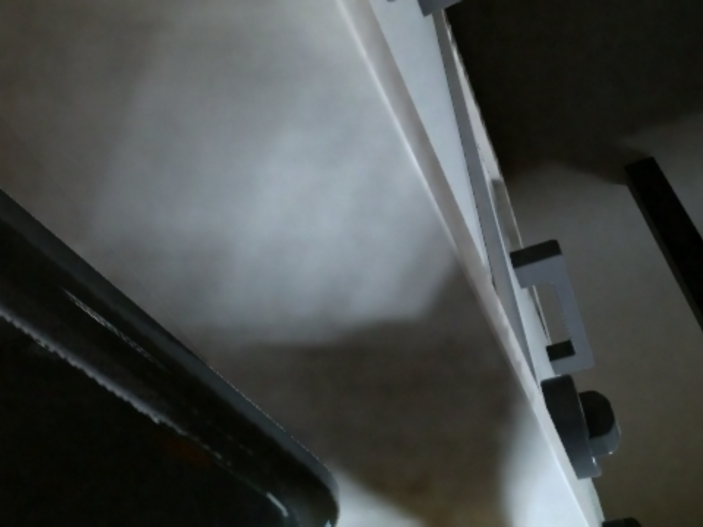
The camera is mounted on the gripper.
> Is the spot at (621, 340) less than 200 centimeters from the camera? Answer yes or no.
Yes.
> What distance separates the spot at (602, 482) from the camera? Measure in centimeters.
About 145.8 centimeters.
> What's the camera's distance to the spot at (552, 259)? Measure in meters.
About 0.311 meters.
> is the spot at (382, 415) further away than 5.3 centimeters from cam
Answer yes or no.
Yes.
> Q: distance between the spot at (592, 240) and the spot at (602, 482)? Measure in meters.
About 0.894 meters.
